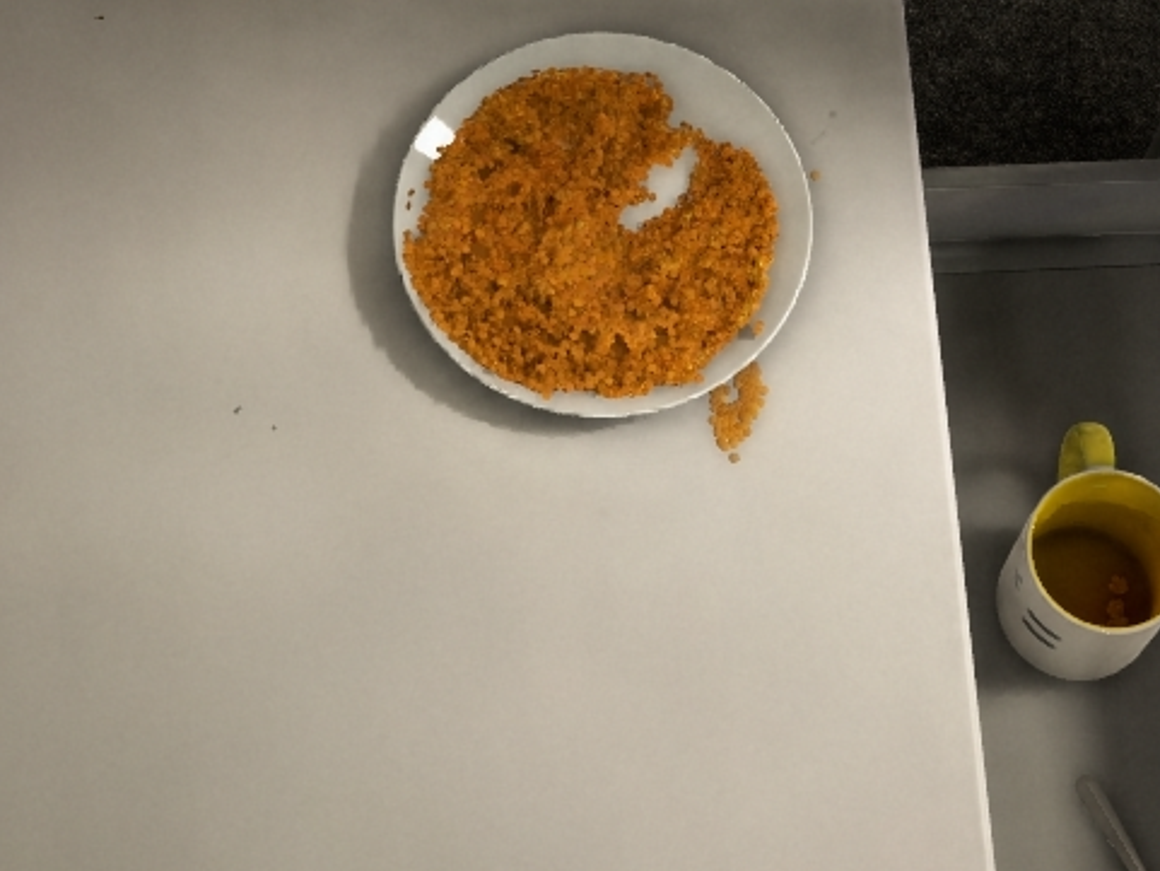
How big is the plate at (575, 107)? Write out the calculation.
Physical span: about 18.8 cm
Edge pixels: (393, 224), (812, 224)
Apparent span = 812 - 393 = 419 px
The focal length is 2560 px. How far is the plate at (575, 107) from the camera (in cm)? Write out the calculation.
Depth = focal length * physical span / apparent span = 2560 * 18.8 / 419 = 114.9 cm
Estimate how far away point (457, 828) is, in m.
1.069
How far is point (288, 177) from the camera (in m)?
1.172
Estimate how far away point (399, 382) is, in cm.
113.9
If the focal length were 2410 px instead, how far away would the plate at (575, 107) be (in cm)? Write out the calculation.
Depth = focal length * physical span / apparent span = 2410 * 18.8 / 419 = 108.1 cm
